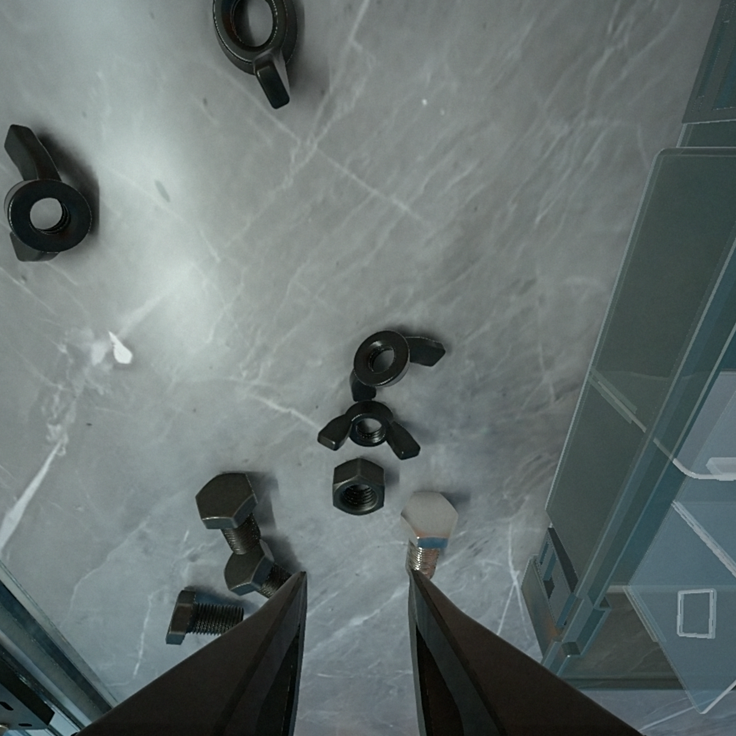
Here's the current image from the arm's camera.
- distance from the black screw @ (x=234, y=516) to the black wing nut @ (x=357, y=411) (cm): 7.0
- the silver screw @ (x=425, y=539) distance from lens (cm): 17.0
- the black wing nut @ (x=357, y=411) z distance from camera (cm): 15.9
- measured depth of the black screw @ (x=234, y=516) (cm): 16.4
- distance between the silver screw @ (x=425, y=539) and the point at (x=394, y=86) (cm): 16.8
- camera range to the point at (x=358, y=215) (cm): 12.6
